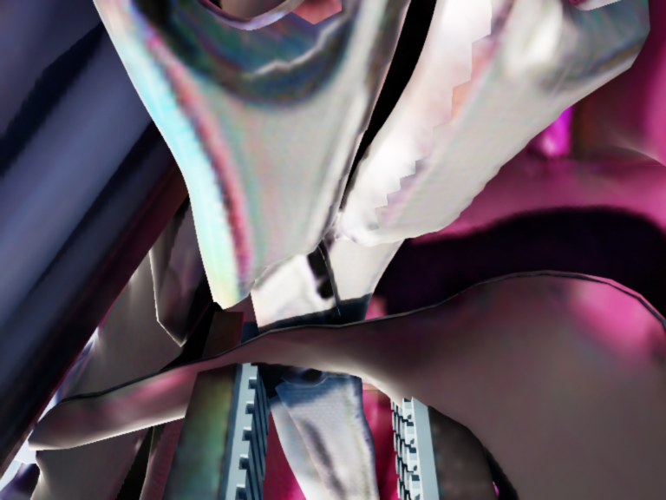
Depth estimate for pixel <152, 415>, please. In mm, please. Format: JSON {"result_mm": 103}
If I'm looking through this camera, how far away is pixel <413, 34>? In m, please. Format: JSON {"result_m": 0.102}
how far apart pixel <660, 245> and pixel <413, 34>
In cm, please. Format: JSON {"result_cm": 4.8}
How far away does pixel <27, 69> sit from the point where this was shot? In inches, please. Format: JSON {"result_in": 3.0}
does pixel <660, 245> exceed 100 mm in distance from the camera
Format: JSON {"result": false}
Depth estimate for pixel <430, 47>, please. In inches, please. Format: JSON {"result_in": 2.7}
